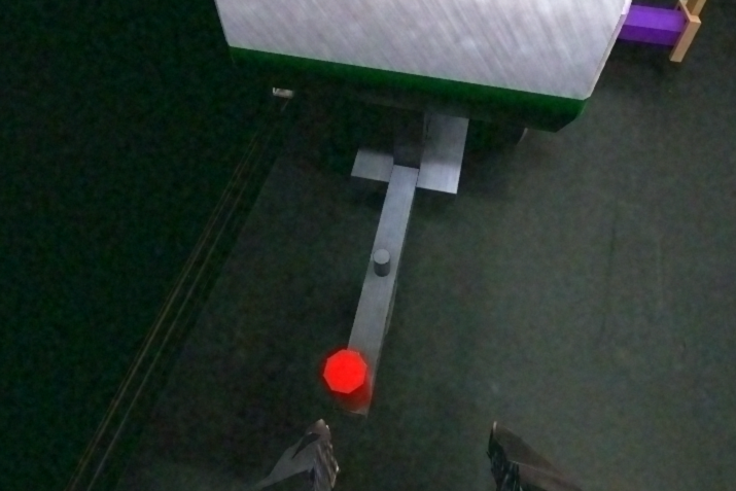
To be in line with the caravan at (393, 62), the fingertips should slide 7 mm left.
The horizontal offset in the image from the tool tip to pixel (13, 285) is 186 mm left.
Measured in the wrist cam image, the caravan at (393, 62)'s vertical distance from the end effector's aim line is 132 mm up.
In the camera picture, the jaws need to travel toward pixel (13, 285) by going up.
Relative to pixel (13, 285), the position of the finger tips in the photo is lower.
